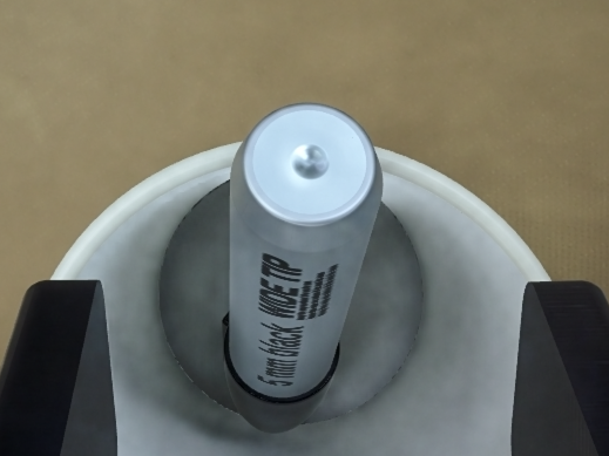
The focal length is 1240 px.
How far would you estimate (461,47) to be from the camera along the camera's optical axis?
0.963 ft

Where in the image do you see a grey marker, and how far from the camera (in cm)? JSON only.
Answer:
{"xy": [281, 165], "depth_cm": 16.1}

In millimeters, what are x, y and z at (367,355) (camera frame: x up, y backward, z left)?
(-30, -292, -15)

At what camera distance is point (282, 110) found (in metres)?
0.16

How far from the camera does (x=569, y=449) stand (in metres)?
0.10

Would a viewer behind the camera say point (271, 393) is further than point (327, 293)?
Yes

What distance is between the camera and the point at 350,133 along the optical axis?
0.536 ft

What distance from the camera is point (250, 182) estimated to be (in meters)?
0.16

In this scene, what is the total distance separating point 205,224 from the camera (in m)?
0.29

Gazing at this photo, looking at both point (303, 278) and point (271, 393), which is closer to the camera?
point (303, 278)

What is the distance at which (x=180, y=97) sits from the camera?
0.29 meters

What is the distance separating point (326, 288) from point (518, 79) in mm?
131

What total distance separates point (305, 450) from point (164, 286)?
0.163 ft

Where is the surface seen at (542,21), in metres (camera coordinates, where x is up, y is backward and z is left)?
(0.049, -0.293, -0.056)

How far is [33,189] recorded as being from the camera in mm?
296

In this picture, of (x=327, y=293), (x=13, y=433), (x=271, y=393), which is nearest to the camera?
(x=13, y=433)

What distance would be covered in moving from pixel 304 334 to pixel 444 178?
35mm

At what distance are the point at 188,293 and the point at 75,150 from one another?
4.4cm
